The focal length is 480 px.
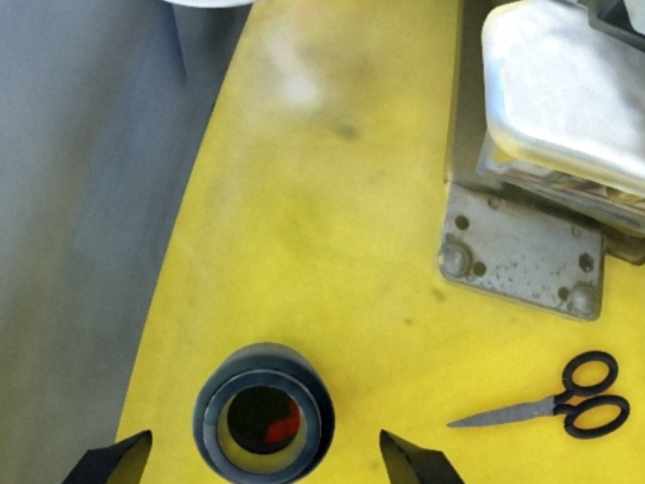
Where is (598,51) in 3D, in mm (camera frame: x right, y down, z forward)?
(153, -105, 220)

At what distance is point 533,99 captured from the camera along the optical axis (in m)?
0.21

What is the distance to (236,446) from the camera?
0.16 m

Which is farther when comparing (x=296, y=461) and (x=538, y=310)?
(x=538, y=310)

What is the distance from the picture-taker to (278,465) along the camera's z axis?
0.456 feet

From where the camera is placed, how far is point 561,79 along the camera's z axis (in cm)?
21.5

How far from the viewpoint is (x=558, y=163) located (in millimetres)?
210

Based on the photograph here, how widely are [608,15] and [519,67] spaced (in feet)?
0.22

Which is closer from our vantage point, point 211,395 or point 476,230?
point 211,395

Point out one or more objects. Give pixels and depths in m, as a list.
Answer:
- dark thread cone (271, 360): 0.151 m
- black handled scissors (528, 413): 0.310 m

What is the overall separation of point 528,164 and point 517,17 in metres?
0.09

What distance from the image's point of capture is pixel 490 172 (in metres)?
0.30

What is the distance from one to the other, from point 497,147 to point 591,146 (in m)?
0.09

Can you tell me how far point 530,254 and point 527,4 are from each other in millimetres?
178

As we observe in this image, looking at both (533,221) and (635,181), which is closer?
(635,181)

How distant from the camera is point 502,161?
11.22 inches

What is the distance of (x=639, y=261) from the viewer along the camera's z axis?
354mm

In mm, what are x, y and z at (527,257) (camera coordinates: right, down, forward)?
(152, 9, 332)
